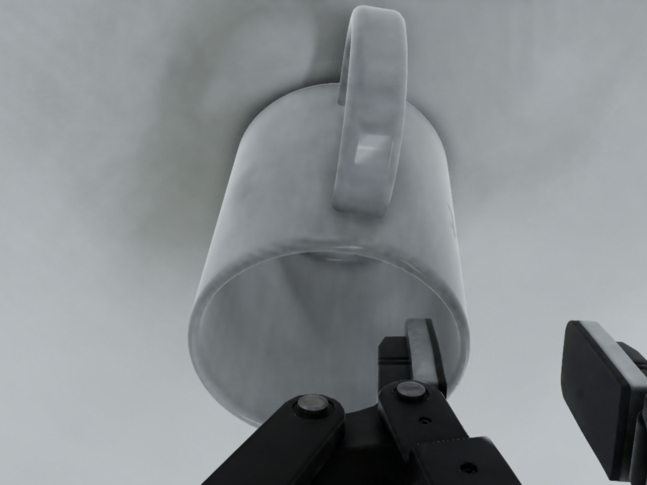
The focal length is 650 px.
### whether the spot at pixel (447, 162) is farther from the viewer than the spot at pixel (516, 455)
no

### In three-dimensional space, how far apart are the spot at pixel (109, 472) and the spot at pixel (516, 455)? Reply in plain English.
The real-world distance between the spot at pixel (109, 472) and the spot at pixel (516, 455) is approximately 9.4 inches.

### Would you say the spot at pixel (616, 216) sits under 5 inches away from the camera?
no

